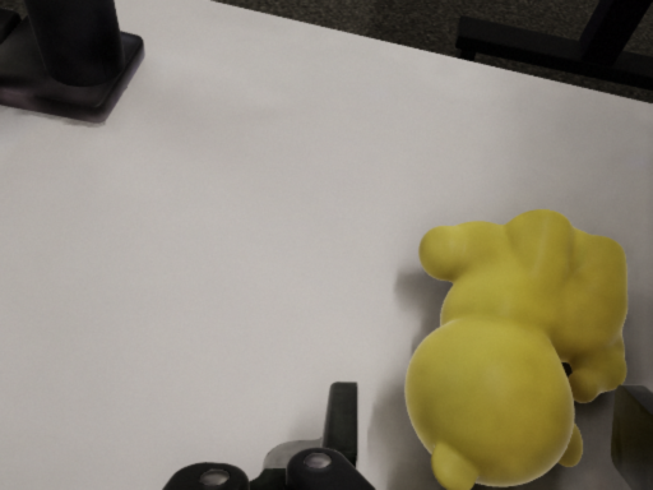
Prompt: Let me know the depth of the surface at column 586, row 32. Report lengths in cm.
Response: Along the camera's viewing axis, the surface at column 586, row 32 is 116.8 centimeters out.

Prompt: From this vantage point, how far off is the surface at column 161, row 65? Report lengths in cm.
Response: The surface at column 161, row 65 lies at roughly 25.6 centimeters from the camera.

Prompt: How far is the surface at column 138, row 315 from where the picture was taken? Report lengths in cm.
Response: The z-distance from the camera to the surface at column 138, row 315 is 19.1 centimeters.

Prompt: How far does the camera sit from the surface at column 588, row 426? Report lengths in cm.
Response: The distance between the lens and the surface at column 588, row 426 is 18.8 centimeters.

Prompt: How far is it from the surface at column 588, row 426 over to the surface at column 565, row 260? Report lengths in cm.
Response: The segment joining the surface at column 588, row 426 and the surface at column 565, row 260 has a length of 5.1 centimeters.

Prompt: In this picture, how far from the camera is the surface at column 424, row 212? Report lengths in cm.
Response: The depth of the surface at column 424, row 212 is 22.8 centimeters.

